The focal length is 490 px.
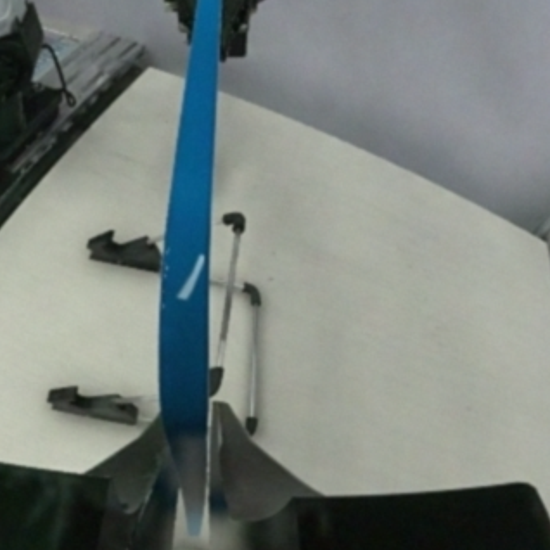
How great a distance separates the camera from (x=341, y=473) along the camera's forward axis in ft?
1.33

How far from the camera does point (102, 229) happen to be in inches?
18.59

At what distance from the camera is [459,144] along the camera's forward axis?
0.71 m

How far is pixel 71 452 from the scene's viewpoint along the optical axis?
13.46 inches

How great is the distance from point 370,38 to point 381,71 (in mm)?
54

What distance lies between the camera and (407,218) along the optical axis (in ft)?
2.09

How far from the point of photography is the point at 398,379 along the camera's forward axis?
48.3cm

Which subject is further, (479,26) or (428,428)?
(479,26)

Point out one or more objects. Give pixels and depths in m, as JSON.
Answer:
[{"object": "whiteboard stand", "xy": [217, 372], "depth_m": 0.301}]

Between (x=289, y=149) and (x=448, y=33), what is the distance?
0.28m

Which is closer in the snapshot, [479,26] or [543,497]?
[543,497]

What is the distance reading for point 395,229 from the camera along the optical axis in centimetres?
61.5

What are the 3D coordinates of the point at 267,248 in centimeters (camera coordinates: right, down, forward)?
(-0.8, -2.9, 52.7)

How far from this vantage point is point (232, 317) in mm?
463

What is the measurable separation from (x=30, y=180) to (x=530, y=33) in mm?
674

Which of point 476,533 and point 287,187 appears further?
point 287,187

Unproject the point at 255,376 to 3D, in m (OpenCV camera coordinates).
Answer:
(-0.017, 0.090, 0.427)

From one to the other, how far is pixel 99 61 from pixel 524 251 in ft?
2.33
